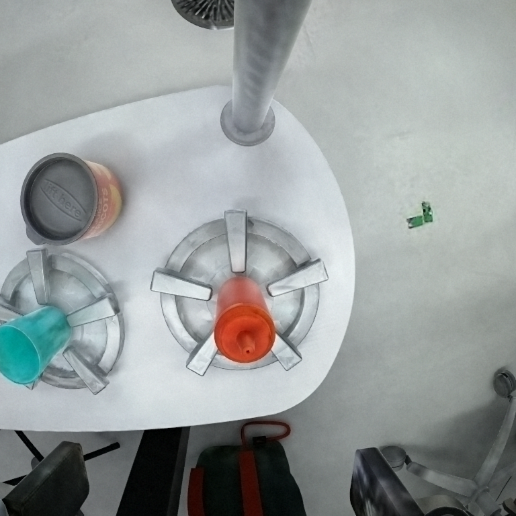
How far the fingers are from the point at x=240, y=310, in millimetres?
Distance from the fingertips to the point at x=240, y=310: 94mm.
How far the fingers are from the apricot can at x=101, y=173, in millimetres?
Distance from the fingertips to the apricot can at x=101, y=173: 211mm.
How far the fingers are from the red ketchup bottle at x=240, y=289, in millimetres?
Distance from the fingertips to the red ketchup bottle at x=240, y=289: 134mm.
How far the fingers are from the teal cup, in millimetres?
Distance from the fingertips to the teal cup: 185mm.
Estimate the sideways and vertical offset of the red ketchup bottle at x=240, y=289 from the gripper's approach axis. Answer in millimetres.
Move the gripper 7mm right and 51mm up.
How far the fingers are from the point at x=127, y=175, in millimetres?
Distance from the fingertips to the point at x=127, y=175: 233mm.
